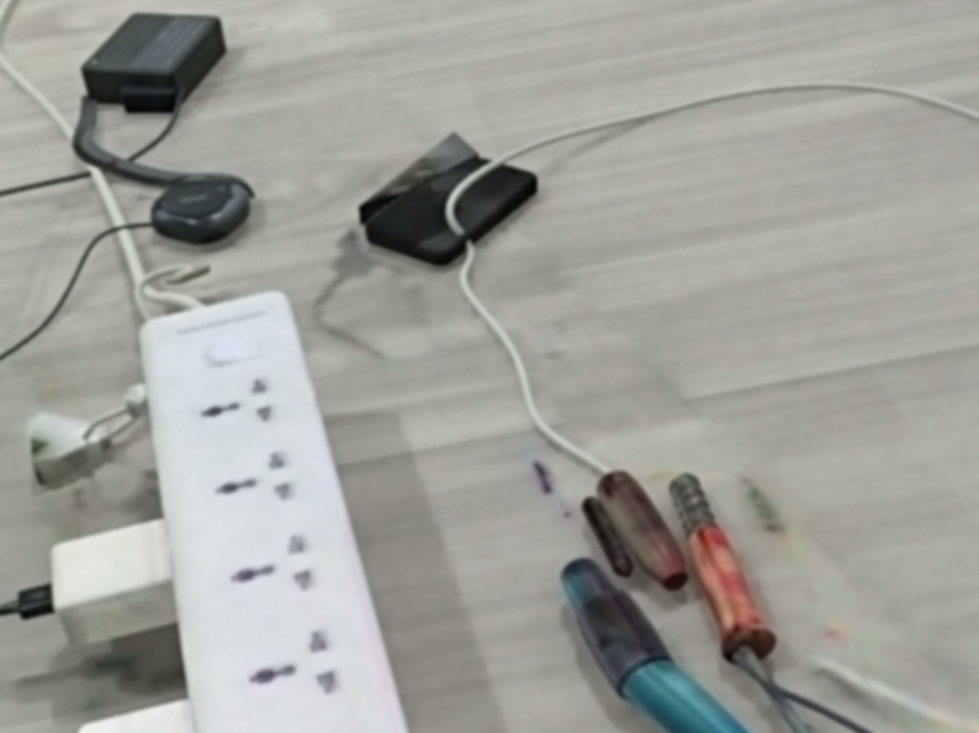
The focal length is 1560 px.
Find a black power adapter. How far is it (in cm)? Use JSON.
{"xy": [153, 77], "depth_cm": 102.2}
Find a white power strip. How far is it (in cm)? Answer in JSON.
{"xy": [250, 519], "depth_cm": 60.7}
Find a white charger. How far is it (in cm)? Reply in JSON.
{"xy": [131, 560], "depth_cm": 63.3}
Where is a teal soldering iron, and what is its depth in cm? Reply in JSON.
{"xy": [663, 685], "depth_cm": 58.4}
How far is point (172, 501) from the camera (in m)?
0.62
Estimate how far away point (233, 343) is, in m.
0.69
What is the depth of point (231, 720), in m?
0.53
